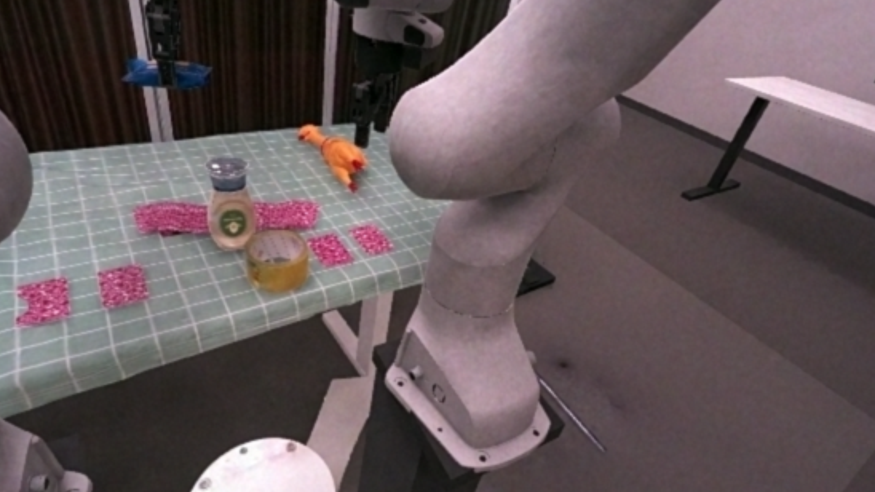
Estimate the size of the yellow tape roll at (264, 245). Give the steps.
Actual size ~ 9.3 cm
Edges: (244, 261), (307, 261)
Apparent size = 307 - 244 = 63 px
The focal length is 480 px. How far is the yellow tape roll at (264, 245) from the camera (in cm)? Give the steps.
Distance from the camera = focal length * actual size / apparent size = 480 * 9.3 / 63 = 70.9 cm
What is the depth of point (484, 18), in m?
1.42
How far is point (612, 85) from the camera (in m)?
0.34
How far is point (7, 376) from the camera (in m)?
0.55
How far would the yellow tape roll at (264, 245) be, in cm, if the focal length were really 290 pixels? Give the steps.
Distance from the camera = focal length * actual size / apparent size = 290 * 9.3 / 63 = 42.8 cm
